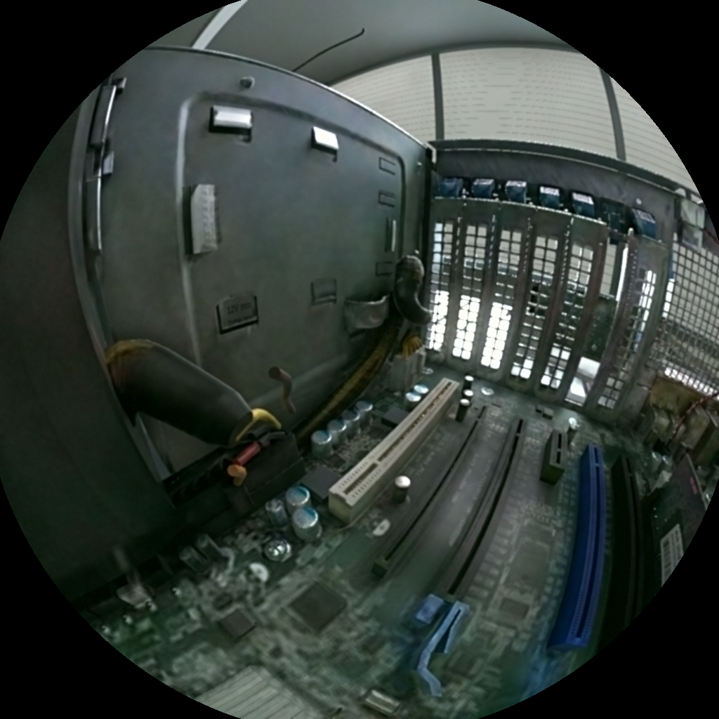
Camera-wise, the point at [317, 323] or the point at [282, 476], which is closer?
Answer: the point at [282, 476]
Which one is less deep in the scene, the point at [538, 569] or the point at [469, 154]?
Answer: the point at [538, 569]
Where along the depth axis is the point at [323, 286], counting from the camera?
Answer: 3.9 inches
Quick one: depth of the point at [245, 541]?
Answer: 2.4 inches
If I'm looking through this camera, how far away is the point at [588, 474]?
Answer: 2.7 inches
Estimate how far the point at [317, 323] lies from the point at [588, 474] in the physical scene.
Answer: 5.1 inches
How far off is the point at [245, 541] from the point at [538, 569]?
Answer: 3.6 inches
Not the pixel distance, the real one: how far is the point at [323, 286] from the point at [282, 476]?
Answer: 2.8 inches
